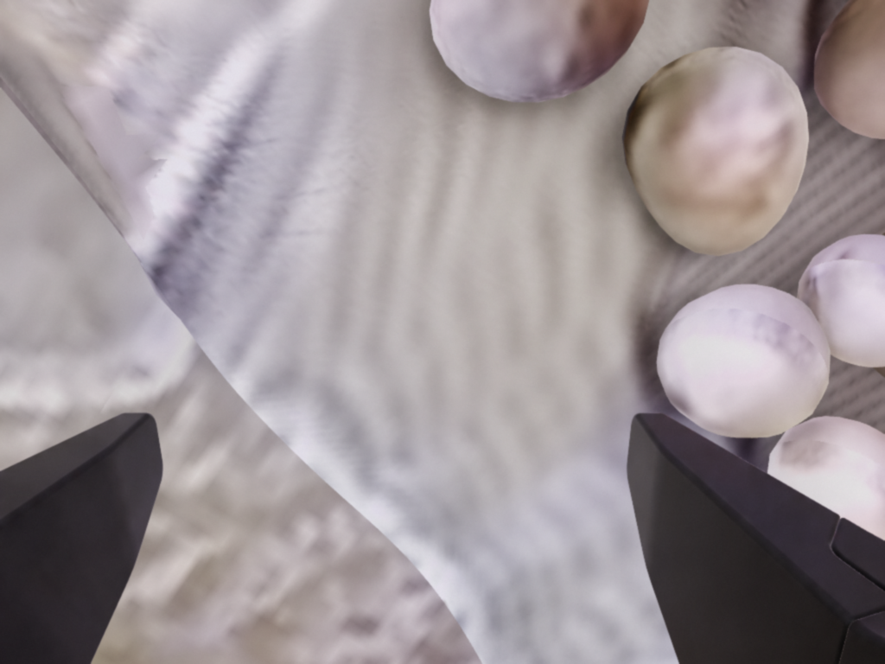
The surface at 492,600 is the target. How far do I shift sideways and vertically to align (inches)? Right: 0.8 inches, down: 3.1 inches.
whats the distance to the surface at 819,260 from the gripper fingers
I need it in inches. Around 4.6 inches.
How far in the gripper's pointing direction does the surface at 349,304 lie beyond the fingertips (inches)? Around 2.6 inches.
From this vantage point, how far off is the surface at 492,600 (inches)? Around 7.7 inches.
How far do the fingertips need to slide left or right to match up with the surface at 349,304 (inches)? Left: 0.5 inches.
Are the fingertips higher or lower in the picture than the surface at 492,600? Higher.
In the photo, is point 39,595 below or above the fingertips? Below.
